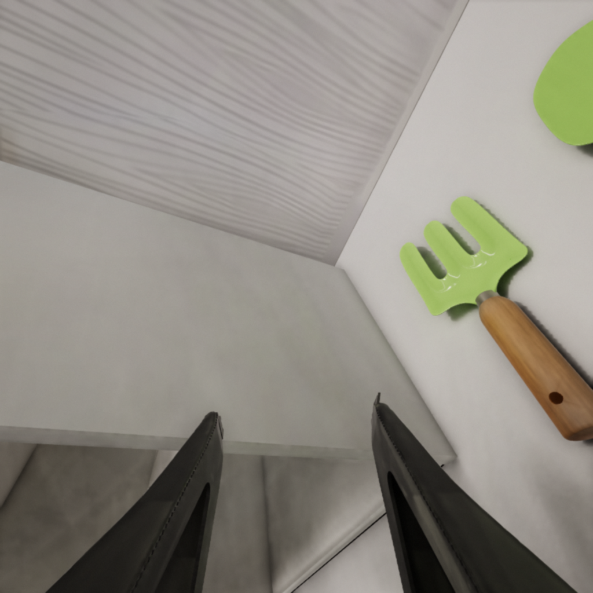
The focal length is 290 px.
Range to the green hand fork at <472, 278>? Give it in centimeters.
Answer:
20.8 cm
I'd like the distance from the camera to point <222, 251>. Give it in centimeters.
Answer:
30.2 cm
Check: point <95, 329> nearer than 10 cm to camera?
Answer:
no
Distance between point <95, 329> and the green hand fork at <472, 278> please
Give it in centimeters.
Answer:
24.3 cm
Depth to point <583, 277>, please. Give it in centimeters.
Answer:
15.8 cm
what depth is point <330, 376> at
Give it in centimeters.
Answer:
21.1 cm
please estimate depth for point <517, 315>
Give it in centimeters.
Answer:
16.8 cm
